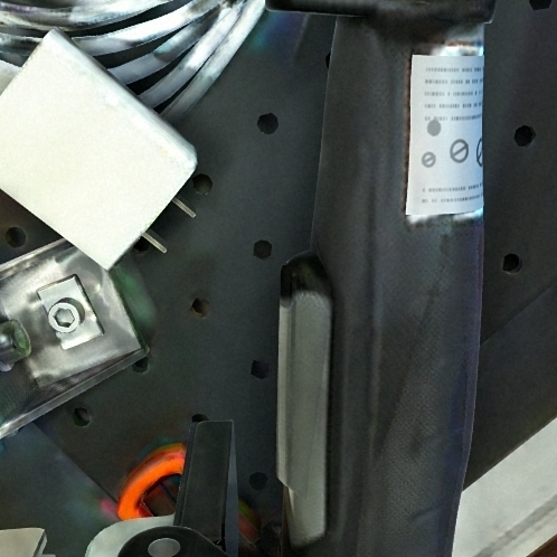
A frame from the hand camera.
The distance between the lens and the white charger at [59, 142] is 22 centimeters.
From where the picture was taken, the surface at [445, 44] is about 19 centimeters away.
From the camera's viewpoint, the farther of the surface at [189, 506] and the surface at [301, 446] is the surface at [301, 446].
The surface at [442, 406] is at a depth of 22 centimeters.
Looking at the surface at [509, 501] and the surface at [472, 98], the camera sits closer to the surface at [472, 98].
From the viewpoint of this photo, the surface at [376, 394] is 21 centimeters away.
